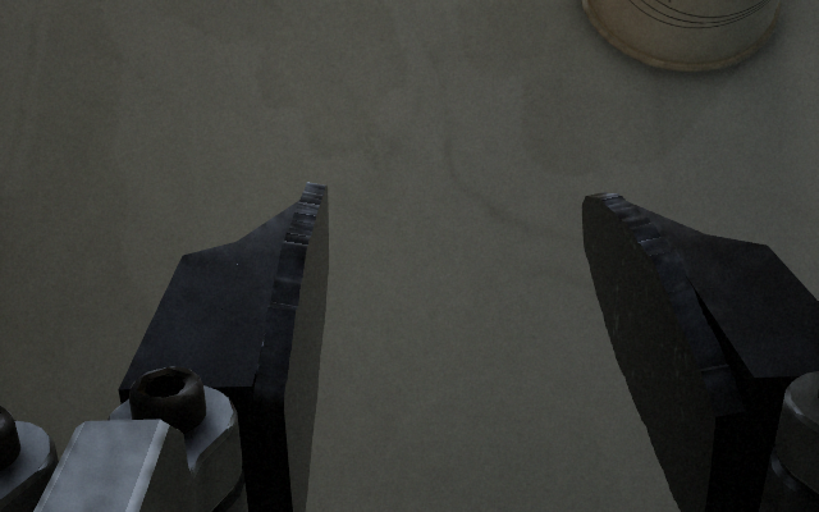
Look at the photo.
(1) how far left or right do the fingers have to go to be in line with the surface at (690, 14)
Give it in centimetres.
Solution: right 9.0 centimeters
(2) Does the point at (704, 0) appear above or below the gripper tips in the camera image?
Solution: above
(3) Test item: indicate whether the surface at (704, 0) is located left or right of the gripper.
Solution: right
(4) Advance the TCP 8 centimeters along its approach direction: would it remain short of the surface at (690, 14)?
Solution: yes
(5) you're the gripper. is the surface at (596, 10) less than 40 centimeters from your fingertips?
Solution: yes
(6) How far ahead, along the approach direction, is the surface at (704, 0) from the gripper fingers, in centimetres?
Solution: 17.5 centimeters
